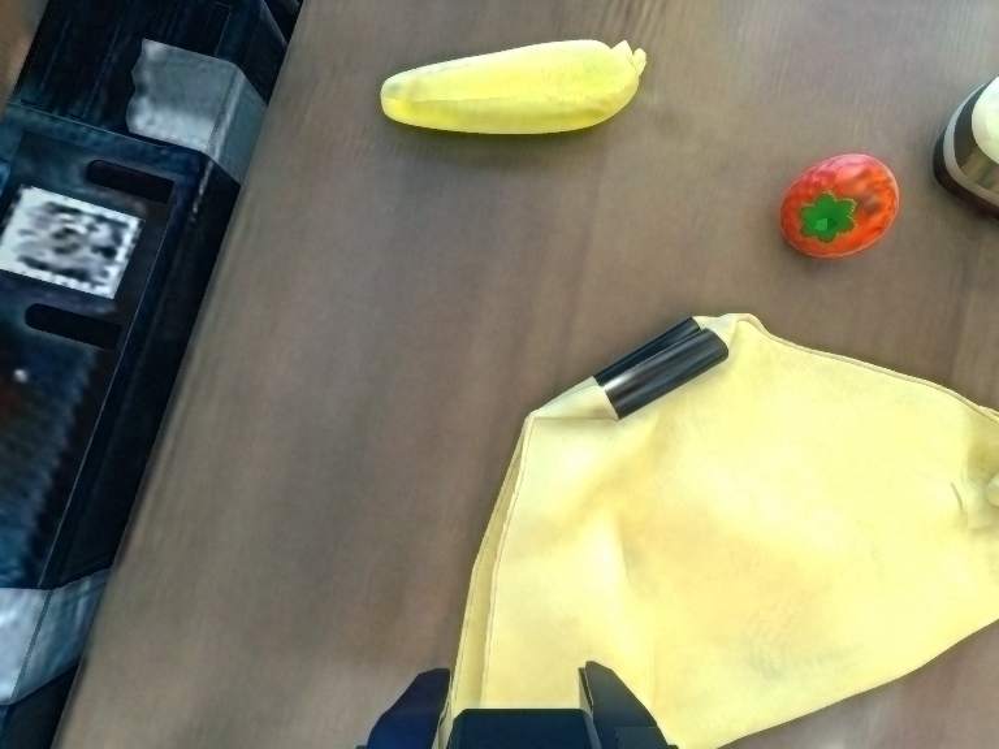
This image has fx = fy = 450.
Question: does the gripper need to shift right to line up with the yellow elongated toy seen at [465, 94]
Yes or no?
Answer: no

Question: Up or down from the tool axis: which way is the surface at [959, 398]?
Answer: up

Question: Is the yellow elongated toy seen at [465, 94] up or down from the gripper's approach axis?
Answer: up

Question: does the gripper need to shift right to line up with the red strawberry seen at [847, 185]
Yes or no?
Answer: yes

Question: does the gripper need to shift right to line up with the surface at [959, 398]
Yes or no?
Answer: yes

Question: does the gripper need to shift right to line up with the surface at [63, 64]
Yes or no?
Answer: no

